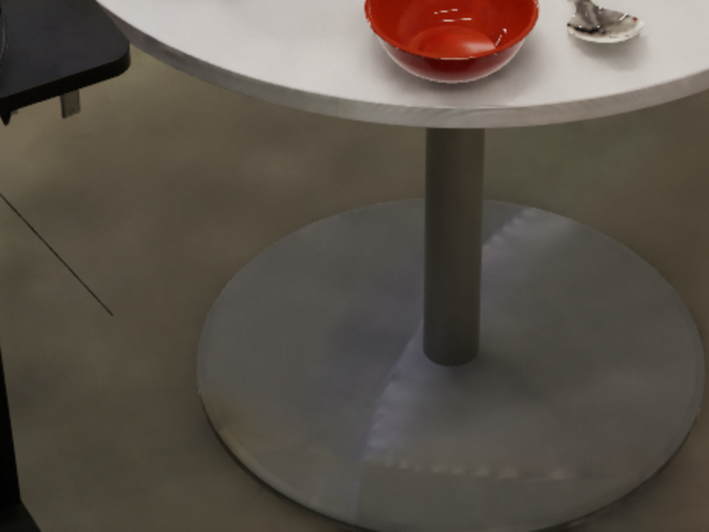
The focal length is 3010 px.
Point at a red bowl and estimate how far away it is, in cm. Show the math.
Location: (450, 9)
Endpoints: (367, 19), (536, 19)
Apparent size = 536 − 367 = 169 px
Real size ≈ 15.8 cm
Distance = focal length × real size ÷ apparent size = 3010 × 15.8 ÷ 169 = 281.4 cm
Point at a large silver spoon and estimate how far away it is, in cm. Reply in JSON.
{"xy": [593, 20], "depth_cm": 289.4}
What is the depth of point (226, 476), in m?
3.429
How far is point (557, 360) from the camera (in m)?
3.555
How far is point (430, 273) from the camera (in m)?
3.473
